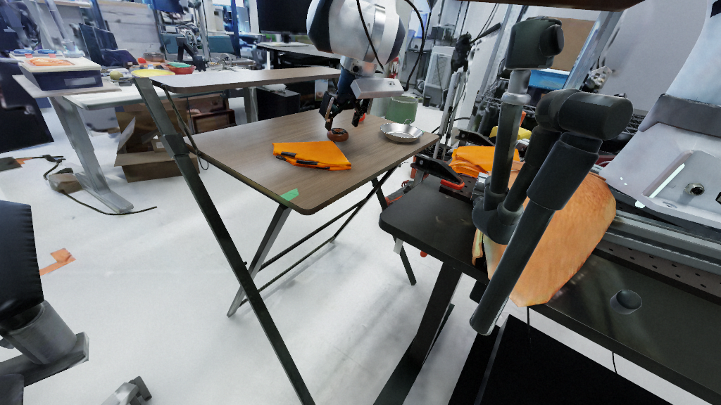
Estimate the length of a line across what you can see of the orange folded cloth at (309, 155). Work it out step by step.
Real span ≈ 16.3 cm
Endpoints: (275, 155), (344, 155)
Apparent span = 344 - 275 = 69 px
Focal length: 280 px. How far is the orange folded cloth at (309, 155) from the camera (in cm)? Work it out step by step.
Distance = focal length * real span / apparent span = 280 * 16.3 / 69 = 66.1 cm
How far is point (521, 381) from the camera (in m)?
0.79
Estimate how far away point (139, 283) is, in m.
1.16
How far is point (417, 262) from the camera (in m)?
1.45
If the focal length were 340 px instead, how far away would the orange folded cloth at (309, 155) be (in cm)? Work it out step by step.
Distance = focal length * real span / apparent span = 340 * 16.3 / 69 = 80.3 cm
